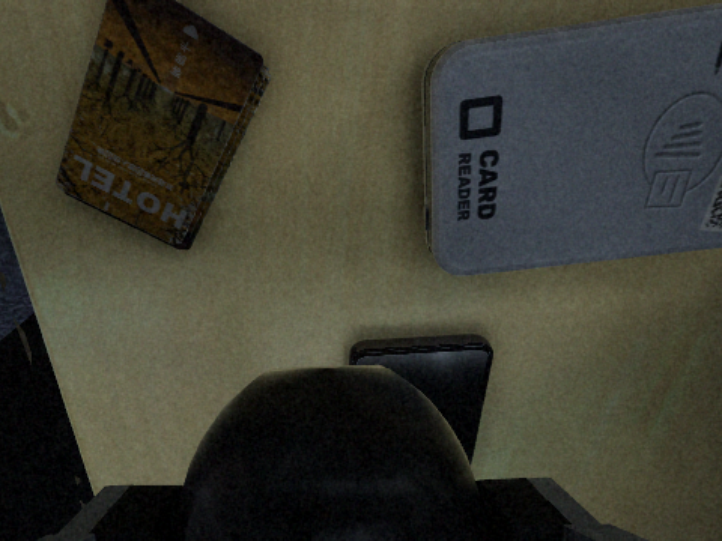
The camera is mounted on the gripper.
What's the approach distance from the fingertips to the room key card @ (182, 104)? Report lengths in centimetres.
6.9 cm along the approach axis.
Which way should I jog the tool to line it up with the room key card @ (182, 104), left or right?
Left, judging by the image.
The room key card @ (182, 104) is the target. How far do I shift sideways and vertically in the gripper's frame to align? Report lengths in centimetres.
The sideways and vertical offset from the gripper's axis to the room key card @ (182, 104) is 5.4 cm to the left and 11.1 cm up.
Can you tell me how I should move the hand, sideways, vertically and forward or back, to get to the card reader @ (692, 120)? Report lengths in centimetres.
12.3 cm to the right, 10.0 cm up and 5.2 cm forward to reach the card reader @ (692, 120).
